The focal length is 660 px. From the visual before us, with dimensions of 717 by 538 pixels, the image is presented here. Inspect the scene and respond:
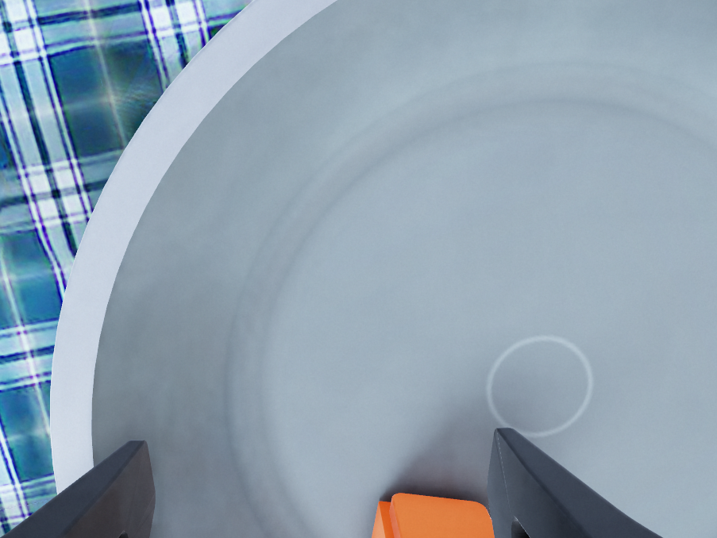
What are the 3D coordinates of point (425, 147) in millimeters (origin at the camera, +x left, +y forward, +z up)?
(-16, 163, 30)

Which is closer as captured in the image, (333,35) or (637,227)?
(333,35)

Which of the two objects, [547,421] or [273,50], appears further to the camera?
[547,421]

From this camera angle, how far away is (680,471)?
0.19m

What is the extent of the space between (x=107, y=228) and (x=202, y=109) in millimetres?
30

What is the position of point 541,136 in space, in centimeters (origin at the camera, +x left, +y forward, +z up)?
(-4.6, 16.4, 3.3)

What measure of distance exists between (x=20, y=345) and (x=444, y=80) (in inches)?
4.99

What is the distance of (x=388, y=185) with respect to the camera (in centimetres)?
16.4

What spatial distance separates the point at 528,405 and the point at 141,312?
0.10 meters

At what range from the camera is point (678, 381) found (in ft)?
0.60

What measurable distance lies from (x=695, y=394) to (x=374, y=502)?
0.307ft

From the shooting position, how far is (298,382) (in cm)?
17.4

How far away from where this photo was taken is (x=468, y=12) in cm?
13.6

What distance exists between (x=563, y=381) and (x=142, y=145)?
12.4 cm

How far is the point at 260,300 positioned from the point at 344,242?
0.03 meters

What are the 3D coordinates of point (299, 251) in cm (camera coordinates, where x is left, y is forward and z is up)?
(1.5, 16.6, 0.4)

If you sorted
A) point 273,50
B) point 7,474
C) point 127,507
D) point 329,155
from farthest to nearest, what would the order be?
point 7,474 > point 329,155 > point 273,50 > point 127,507

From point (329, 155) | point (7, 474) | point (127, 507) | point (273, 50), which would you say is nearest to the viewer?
point (127, 507)

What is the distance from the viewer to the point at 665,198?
0.17 m

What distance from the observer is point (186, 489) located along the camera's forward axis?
15.9 cm

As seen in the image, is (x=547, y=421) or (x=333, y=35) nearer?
(x=333, y=35)

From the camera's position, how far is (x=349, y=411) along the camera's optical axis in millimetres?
177

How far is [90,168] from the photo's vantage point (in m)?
0.16
